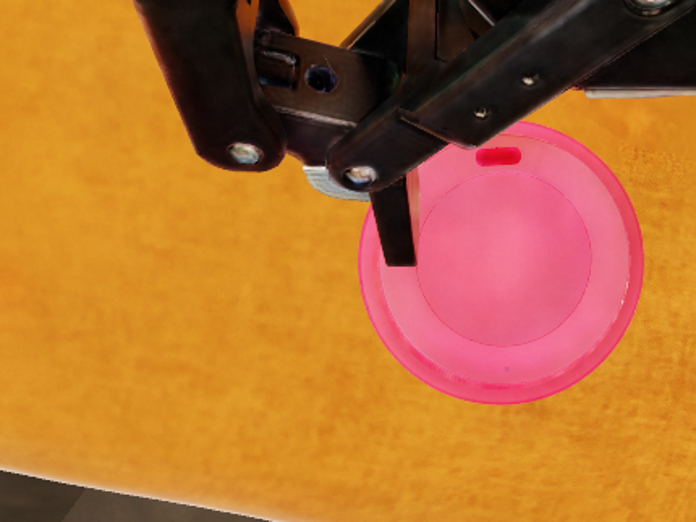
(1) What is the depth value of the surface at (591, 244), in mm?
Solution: ~201 millimetres
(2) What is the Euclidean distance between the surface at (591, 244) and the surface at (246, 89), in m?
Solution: ~0.138 metres
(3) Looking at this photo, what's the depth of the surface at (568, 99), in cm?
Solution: ~37.4 centimetres
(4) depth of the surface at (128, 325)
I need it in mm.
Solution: ~420 millimetres
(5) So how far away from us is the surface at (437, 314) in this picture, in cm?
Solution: ~20.9 centimetres
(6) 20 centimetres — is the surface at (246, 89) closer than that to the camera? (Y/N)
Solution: Y
